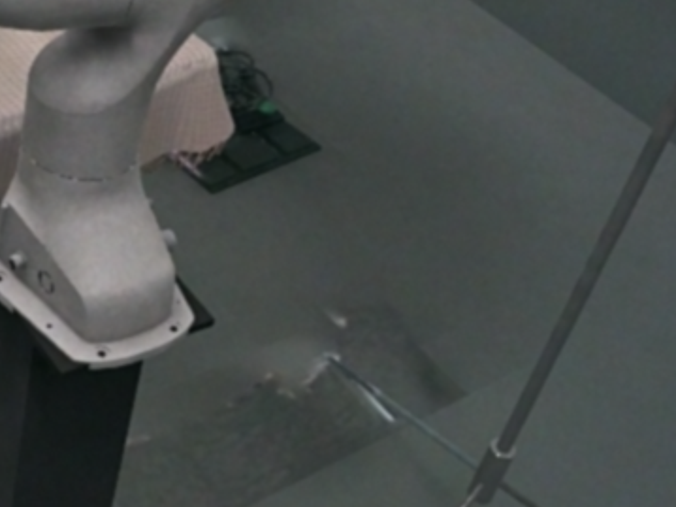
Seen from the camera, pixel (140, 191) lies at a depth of 1.21 m.
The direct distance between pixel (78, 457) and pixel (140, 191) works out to 0.35 m.
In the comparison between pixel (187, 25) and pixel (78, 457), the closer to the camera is pixel (187, 25).
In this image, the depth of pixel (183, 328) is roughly 1.23 m.
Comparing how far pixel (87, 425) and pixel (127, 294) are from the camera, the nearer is pixel (127, 294).
